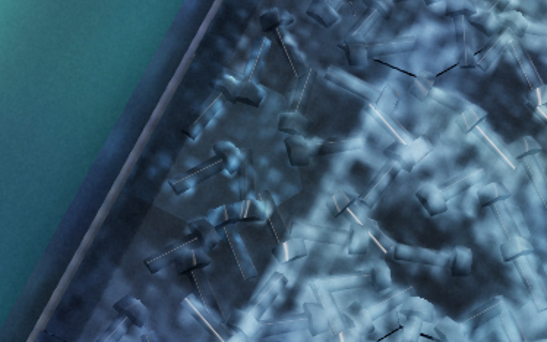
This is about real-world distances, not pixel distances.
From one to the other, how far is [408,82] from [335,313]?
0.123 feet

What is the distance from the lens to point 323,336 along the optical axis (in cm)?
34.3

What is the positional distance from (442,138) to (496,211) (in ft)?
0.042

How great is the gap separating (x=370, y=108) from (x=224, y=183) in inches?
0.95

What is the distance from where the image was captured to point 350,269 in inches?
13.71

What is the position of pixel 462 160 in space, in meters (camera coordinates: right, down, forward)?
(0.026, -0.002, 0.359)

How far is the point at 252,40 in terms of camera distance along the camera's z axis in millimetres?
360

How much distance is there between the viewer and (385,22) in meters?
0.365

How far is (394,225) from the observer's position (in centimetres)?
35.2

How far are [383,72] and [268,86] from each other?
1.7 cm

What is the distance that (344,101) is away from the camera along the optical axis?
0.358 meters

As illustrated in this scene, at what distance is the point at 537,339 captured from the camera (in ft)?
1.148

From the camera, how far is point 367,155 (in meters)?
0.356

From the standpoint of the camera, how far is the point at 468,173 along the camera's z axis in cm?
35.8

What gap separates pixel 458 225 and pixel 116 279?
4.9 centimetres

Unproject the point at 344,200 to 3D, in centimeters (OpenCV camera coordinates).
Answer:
(1.0, 0.4, 35.0)

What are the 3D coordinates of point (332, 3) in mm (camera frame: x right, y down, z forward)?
(8, -24, 364)
